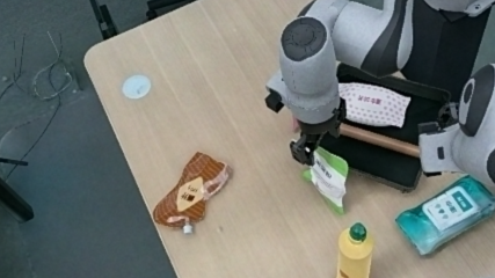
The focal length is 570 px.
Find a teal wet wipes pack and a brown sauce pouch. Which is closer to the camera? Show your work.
Teal wet wipes pack: pixel (441, 224), depth: about 114.3 cm
Brown sauce pouch: pixel (181, 211), depth: about 126.7 cm
Depths: 114.3 < 126.7
Answer: teal wet wipes pack
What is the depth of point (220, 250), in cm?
122.3
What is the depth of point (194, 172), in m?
1.307
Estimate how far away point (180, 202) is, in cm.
128.0
